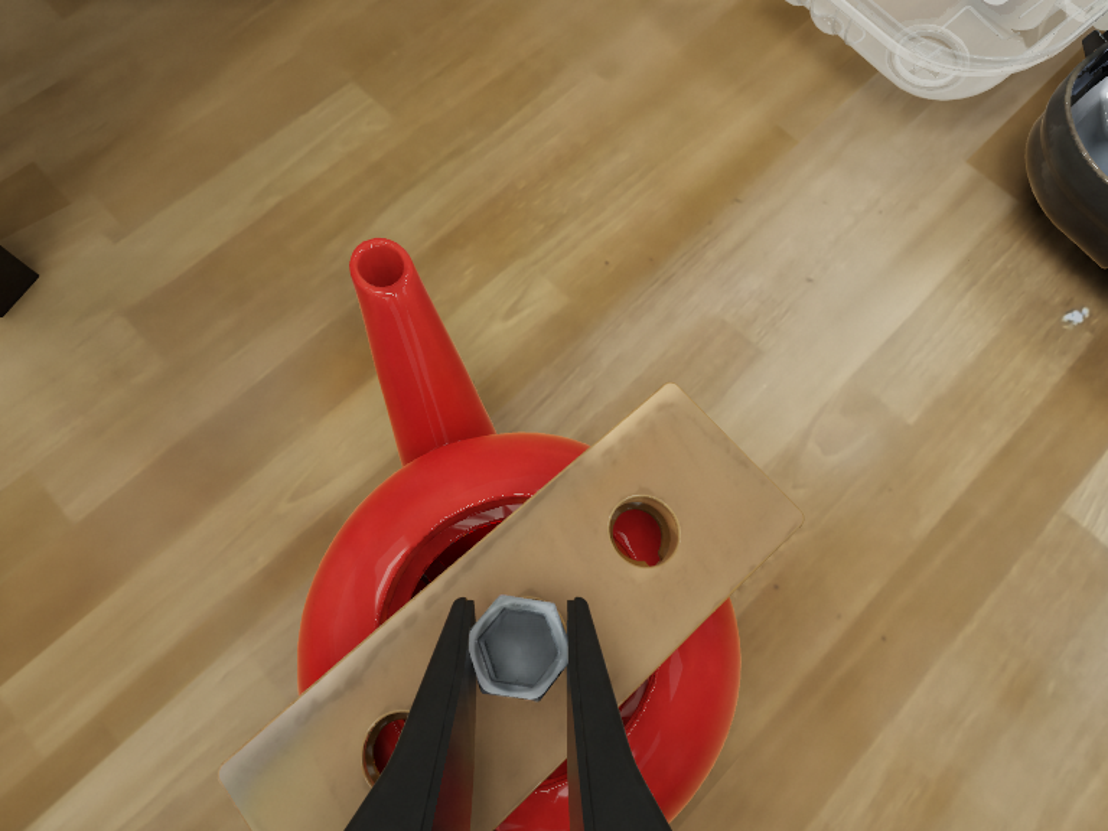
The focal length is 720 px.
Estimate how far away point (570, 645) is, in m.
0.10
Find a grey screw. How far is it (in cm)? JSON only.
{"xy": [534, 642], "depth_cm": 11.4}
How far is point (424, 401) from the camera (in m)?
0.17
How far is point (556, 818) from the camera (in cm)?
13.8
